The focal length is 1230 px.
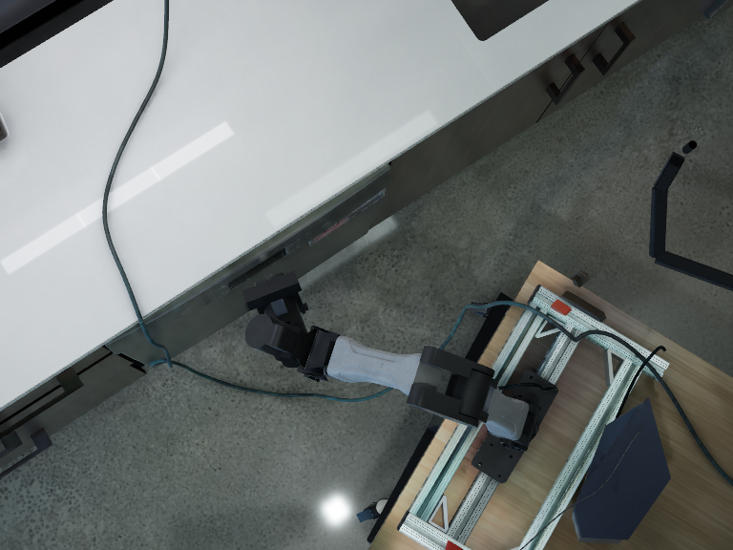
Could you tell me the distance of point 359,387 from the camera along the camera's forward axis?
298.0 cm

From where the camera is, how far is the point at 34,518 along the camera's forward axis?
9.504 feet

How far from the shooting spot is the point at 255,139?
2.168 meters

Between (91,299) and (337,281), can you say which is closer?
(91,299)

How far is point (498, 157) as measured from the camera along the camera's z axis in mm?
3078

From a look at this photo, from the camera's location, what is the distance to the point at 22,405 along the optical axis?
88.72 inches

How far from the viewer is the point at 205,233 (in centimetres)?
214.0

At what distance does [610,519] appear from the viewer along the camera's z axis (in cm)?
200.1

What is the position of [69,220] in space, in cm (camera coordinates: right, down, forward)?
(-51.4, -9.5, 213.1)

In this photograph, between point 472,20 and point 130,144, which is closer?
point 130,144

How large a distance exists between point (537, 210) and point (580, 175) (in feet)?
0.468

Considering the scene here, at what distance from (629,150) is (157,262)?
1.437 metres

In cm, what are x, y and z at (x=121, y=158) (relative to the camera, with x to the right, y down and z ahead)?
(-42.7, -20.2, 215.1)

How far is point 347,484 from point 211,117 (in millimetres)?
1121

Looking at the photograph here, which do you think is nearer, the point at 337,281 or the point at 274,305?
the point at 274,305

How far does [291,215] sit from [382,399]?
0.935 meters

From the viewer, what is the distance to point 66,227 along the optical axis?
2.129m
